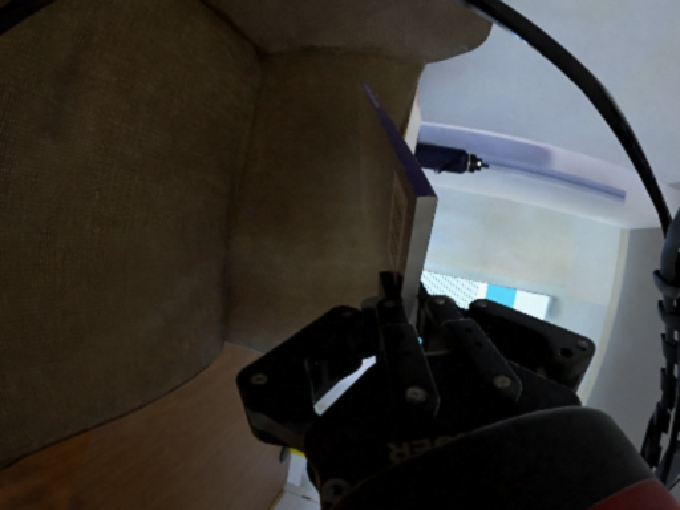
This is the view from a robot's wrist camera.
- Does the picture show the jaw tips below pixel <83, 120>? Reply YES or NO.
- YES.
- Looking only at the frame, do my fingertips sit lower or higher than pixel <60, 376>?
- The fingertips are higher in the frame.
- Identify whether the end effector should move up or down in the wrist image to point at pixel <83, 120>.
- Should be up.
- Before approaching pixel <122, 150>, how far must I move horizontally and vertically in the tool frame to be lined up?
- You'd move 0.263 meters to the left and 0.096 meters up.
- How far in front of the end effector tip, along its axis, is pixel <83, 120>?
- It's 0.077 meters.
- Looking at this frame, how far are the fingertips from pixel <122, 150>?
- I estimate 0.305 meters.
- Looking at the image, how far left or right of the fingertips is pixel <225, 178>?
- About 0.219 meters to the left, I think.
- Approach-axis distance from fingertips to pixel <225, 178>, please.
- I'd say 0.321 meters.
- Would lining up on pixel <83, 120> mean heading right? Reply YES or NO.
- NO
